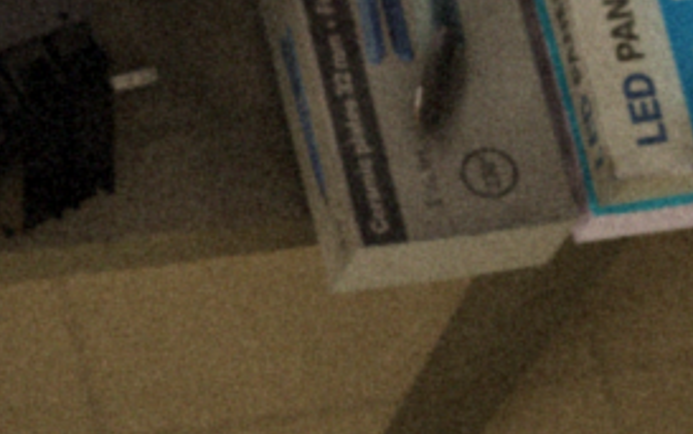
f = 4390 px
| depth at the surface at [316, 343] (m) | 2.78 |
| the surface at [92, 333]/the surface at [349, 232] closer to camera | surface at [349, 232] |
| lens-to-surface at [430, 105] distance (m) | 2.00 |
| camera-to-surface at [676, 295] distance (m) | 2.85 |
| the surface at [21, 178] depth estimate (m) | 1.91 |
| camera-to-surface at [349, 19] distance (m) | 2.02 |
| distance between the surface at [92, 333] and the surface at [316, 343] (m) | 0.14 |
